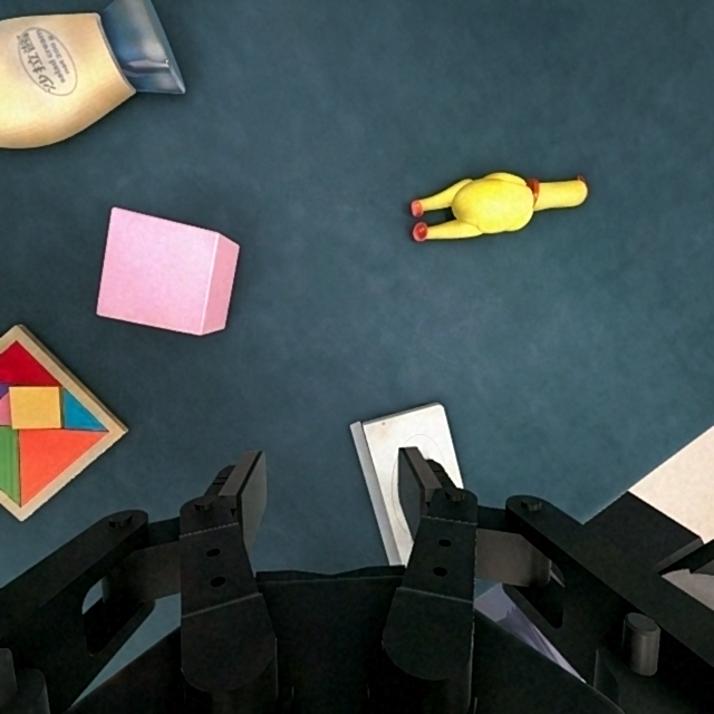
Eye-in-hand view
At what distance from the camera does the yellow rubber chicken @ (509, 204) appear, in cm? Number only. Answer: 31.5
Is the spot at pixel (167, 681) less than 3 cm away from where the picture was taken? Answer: No.
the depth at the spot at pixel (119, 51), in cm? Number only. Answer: 28.0
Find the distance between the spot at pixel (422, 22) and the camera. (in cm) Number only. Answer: 32.5
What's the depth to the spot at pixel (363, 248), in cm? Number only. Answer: 34.7
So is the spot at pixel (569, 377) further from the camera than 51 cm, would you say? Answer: No.
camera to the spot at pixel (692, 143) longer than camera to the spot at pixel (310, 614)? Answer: Yes.
